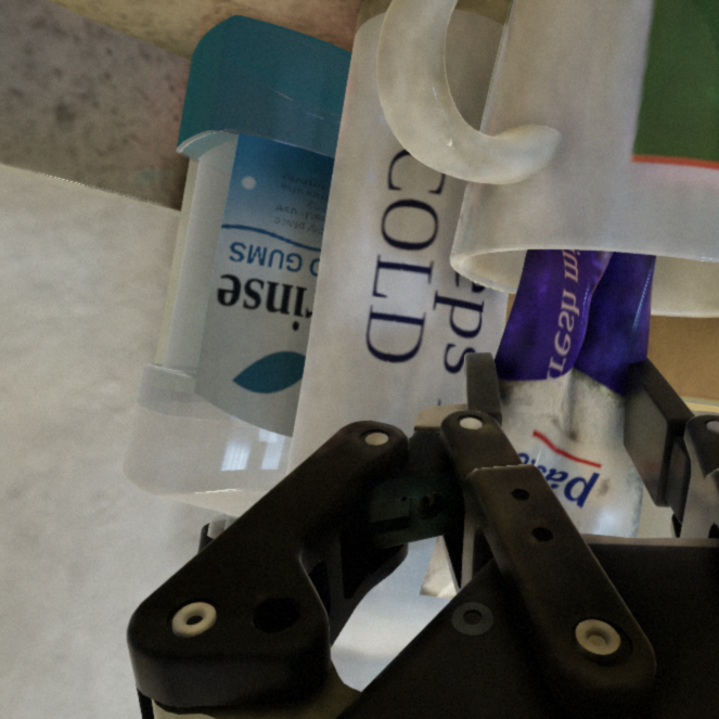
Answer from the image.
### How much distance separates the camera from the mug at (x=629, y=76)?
118 mm

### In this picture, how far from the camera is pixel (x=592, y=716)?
65 mm

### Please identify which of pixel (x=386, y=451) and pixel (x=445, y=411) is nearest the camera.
Pixel (x=386, y=451)

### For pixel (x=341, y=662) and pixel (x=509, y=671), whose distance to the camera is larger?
Pixel (x=341, y=662)

